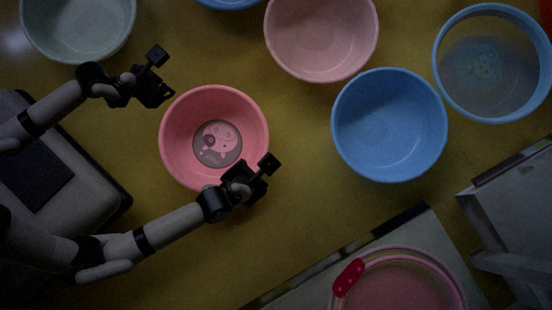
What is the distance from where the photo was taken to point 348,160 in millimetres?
1509

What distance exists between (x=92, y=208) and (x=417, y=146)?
3.224 feet

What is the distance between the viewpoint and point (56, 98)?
110.2 centimetres

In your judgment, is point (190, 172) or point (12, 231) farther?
point (190, 172)

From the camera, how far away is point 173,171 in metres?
1.497

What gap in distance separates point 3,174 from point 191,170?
520 millimetres

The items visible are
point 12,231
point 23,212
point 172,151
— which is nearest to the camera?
point 12,231

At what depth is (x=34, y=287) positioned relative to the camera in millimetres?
1393

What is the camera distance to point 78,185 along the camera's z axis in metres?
1.403

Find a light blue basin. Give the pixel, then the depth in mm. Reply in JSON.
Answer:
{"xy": [390, 133], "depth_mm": 1644}

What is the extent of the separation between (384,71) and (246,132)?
0.462 m

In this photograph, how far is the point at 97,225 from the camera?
141.7 cm

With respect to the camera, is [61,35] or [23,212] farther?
[61,35]

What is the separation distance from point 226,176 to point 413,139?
696 millimetres

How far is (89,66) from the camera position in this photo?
1115 millimetres

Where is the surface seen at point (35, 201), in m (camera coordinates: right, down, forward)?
(-0.643, 0.126, 1.389)

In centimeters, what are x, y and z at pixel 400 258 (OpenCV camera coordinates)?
(32.3, 27.0, 134.5)

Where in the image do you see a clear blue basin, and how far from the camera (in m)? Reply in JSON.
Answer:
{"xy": [508, 50], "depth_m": 1.676}

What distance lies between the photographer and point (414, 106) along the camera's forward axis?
1.642 m
